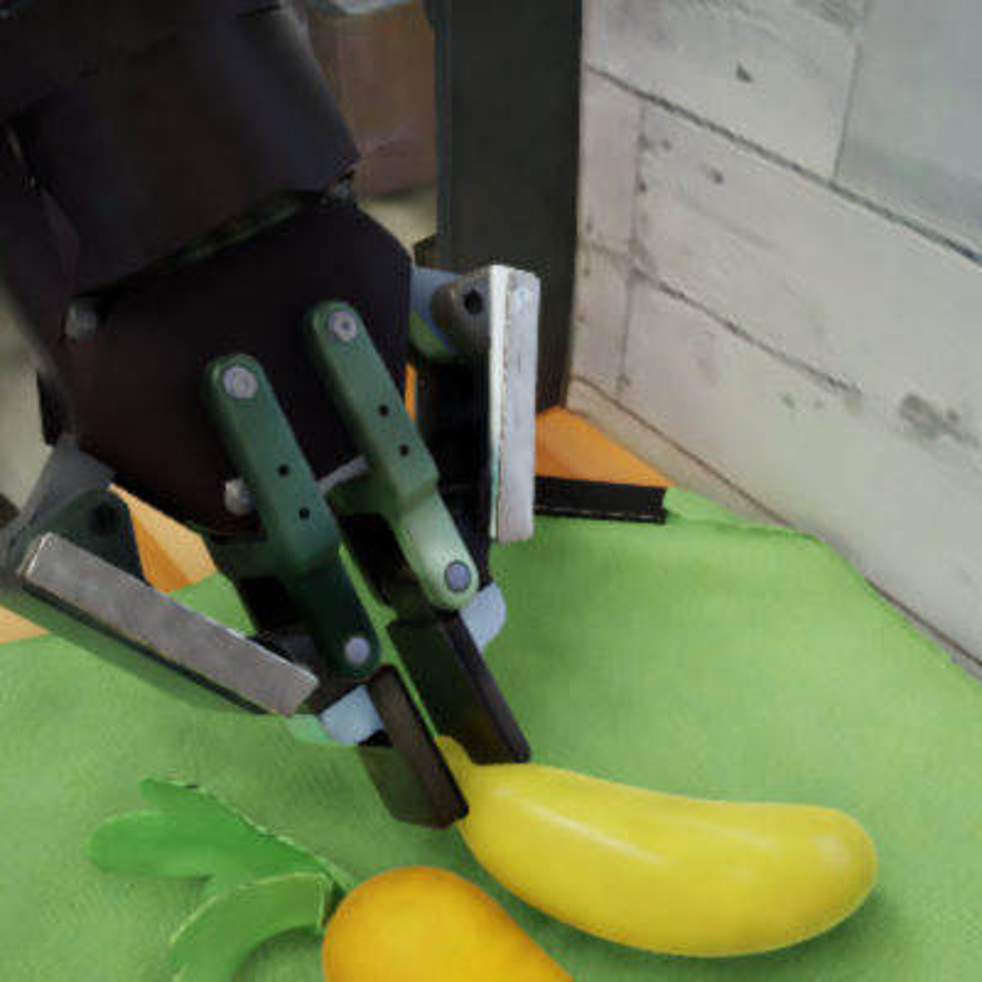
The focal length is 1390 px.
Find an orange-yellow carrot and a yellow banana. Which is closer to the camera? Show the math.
Orange-yellow carrot: pixel (295, 887), depth ≈ 30.1 cm
Yellow banana: pixel (600, 843), depth ≈ 27.0 cm
Compare the depths: 27.0 < 30.1
Answer: yellow banana
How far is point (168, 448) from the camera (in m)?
0.254
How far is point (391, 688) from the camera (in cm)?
27.7
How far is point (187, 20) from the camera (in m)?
0.233
